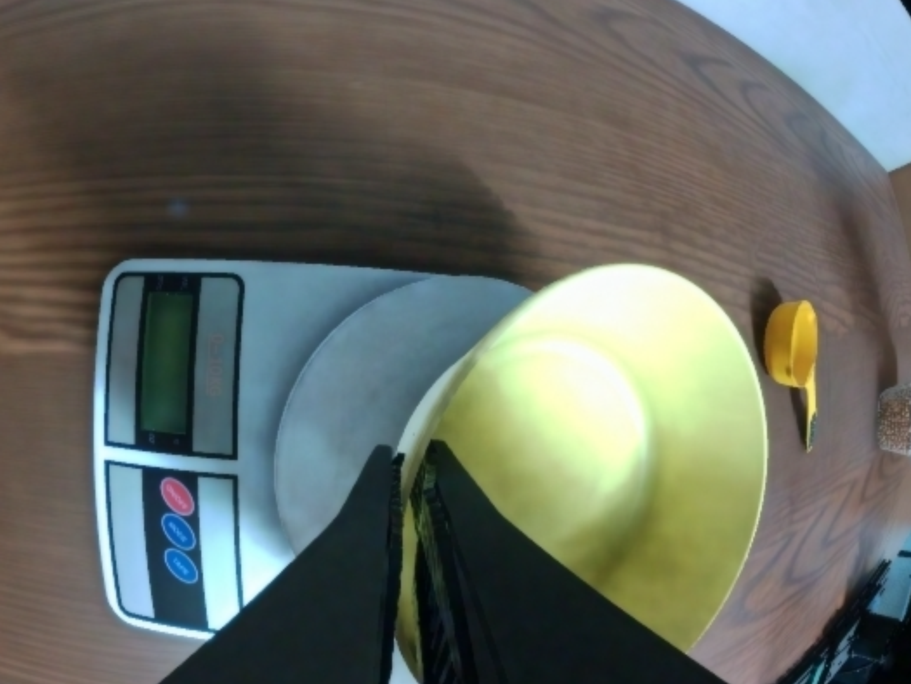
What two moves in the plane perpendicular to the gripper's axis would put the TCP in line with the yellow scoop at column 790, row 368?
To center the yellow scoop at column 790, row 368 on the tool axis, the gripper moves 0.273 m right and 0.057 m down.
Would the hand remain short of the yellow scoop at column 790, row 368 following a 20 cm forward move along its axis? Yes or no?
no
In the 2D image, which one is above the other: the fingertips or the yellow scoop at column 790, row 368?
In the 2D image, the yellow scoop at column 790, row 368 is above the fingertips.
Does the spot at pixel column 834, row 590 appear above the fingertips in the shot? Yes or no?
No.
